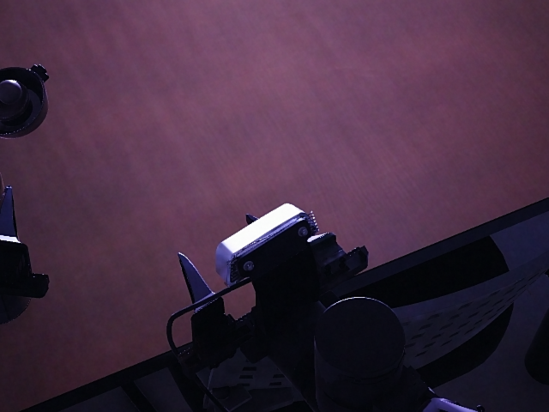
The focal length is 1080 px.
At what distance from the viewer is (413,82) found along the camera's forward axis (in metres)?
1.194

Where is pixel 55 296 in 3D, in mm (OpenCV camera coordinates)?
(-208, 86, 1019)

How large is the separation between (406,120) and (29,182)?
1.322 feet

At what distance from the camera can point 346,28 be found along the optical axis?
123.9 centimetres

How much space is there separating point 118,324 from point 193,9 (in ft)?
1.381

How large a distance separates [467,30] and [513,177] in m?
0.213

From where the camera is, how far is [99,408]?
1.759 meters

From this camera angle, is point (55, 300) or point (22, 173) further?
point (22, 173)

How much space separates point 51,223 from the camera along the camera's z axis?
3.502ft

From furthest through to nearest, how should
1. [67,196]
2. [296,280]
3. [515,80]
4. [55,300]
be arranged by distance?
[515,80]
[67,196]
[55,300]
[296,280]

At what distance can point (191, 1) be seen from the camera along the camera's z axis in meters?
1.255

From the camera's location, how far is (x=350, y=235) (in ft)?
3.517

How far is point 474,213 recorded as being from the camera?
1.094 m

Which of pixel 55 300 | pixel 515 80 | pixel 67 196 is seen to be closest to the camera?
pixel 55 300

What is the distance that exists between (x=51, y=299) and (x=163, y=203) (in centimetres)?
15.1

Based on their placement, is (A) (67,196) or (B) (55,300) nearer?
(B) (55,300)

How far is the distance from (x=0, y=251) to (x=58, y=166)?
1.022ft

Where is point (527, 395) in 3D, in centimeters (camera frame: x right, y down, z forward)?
(42.3, 31.7, 180.2)

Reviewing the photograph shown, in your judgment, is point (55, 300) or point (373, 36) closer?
point (55, 300)

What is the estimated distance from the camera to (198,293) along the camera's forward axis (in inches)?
32.67

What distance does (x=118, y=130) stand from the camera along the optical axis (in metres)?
1.139

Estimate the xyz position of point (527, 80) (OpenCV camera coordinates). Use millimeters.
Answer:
(282, -140, 1202)

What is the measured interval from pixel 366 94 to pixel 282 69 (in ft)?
0.322
